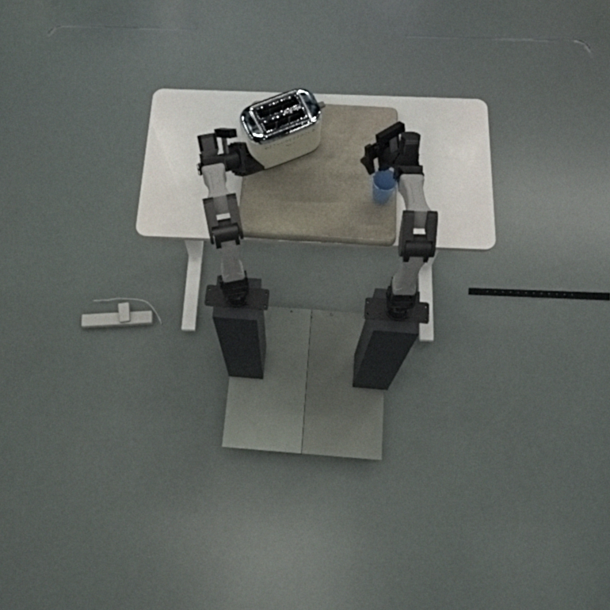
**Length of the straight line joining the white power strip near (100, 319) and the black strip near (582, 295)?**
6.7 ft

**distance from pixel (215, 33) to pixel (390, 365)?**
6.6 ft

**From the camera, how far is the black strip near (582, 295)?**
10.3 ft

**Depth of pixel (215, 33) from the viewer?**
11.8 ft

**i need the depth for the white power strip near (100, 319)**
9.9 ft

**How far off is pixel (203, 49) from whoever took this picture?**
11.7 ft

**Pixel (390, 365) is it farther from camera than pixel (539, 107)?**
no

